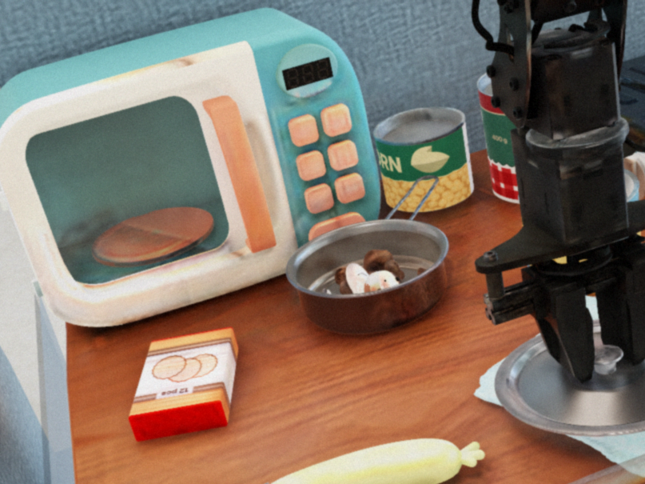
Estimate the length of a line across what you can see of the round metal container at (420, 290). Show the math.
Physical span ≈ 9.6 cm
Edges: (304, 313), (444, 233)
Span in the image = sqrt((444 - 304)^2 + (313 - 233)^2) = 161 px
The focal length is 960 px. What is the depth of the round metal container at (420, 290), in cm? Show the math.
Distance = focal length * physical span / span in the image = 960 * 9.6 / 161 = 57.2 cm
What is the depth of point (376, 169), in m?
0.622
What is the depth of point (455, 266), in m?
0.599
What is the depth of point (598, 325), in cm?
47.3
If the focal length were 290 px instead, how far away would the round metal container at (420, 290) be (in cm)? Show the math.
Distance = focal length * physical span / span in the image = 290 * 9.6 / 161 = 17.3 cm
